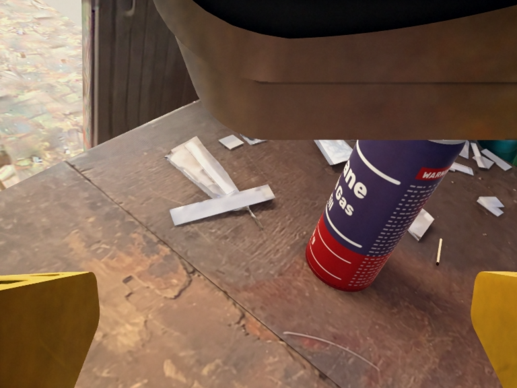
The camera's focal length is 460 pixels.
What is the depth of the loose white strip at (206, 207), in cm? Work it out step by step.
True size ~ 9.8 cm
Endpoints: (171, 217), (271, 190)
Apparent size = sqrt((271 - 171)**2 + (217 - 190)**2) = 104 px
Distance = focal length * true size / apparent size = 460 * 9.8 / 104 = 43.3 cm
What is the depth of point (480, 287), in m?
0.11
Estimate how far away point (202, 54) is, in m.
0.02
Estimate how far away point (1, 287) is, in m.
0.08
